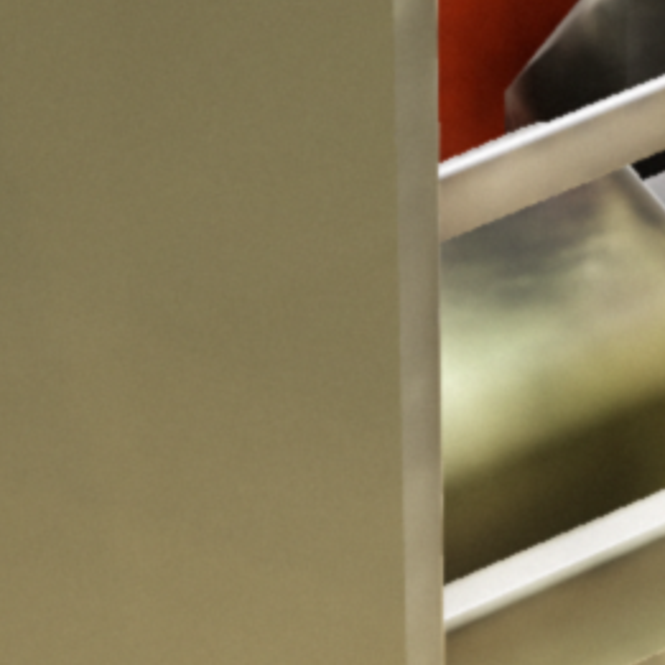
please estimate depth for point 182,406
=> 20.1 in
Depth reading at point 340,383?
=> 20.5 in
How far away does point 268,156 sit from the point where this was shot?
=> 19.3 in
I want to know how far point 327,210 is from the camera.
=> 19.7 in
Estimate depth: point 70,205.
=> 18.8 in
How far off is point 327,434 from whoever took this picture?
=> 20.7 in
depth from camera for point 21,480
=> 19.8 in
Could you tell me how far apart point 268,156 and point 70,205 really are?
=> 1.0 in
